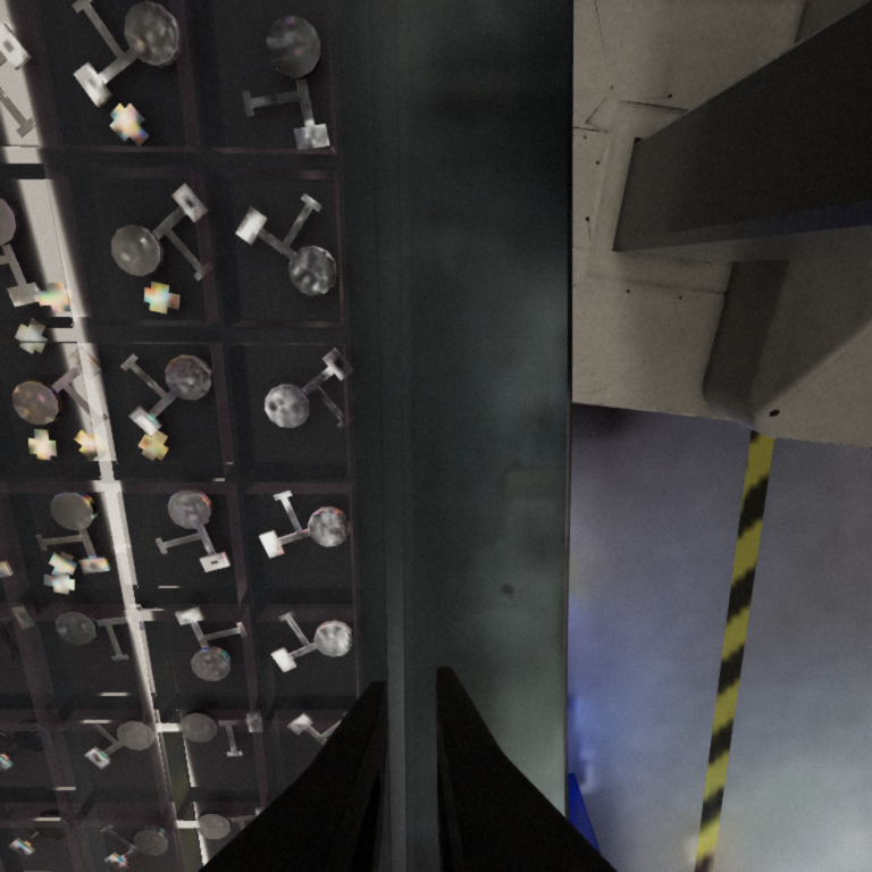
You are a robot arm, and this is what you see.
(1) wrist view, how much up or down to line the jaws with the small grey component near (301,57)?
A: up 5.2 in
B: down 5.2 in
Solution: A
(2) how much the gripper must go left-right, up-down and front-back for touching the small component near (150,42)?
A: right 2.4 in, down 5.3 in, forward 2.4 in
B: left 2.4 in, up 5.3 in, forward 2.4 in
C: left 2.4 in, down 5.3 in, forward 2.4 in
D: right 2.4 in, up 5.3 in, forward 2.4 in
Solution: B
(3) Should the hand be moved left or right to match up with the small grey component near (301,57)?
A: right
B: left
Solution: B
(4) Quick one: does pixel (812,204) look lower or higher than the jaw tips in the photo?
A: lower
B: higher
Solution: B
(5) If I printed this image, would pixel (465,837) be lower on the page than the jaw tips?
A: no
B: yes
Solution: B
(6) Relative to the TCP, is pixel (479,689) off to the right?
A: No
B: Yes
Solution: B
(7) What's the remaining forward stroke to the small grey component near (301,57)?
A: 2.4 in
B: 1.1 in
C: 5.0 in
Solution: A
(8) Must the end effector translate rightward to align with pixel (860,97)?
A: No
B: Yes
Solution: B
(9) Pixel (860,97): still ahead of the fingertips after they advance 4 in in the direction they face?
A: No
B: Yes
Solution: B
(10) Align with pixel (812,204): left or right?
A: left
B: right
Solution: B
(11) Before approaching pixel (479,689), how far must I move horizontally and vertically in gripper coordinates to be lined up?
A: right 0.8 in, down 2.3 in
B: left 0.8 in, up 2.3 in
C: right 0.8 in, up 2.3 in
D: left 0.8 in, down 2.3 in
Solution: A
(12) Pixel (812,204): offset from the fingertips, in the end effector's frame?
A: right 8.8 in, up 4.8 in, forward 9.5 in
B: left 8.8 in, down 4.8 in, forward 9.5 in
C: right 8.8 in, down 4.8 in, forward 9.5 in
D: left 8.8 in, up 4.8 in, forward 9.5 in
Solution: A
